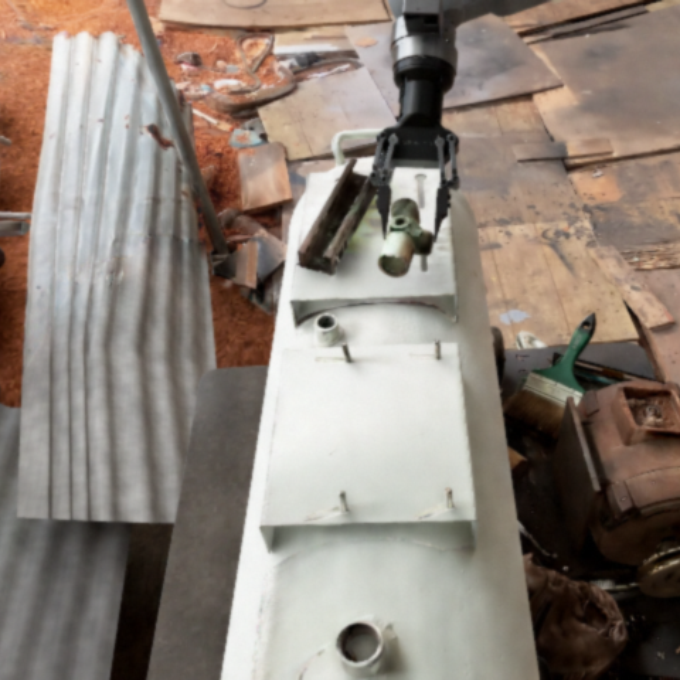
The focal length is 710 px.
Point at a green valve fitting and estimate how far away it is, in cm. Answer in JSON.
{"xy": [401, 231], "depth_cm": 77.8}
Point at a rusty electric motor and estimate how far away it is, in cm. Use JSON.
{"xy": [666, 485], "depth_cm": 84.4}
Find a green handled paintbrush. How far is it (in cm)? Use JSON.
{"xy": [534, 398], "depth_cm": 112.4}
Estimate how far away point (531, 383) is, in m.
1.137
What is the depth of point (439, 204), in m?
0.789
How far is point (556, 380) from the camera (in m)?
1.134
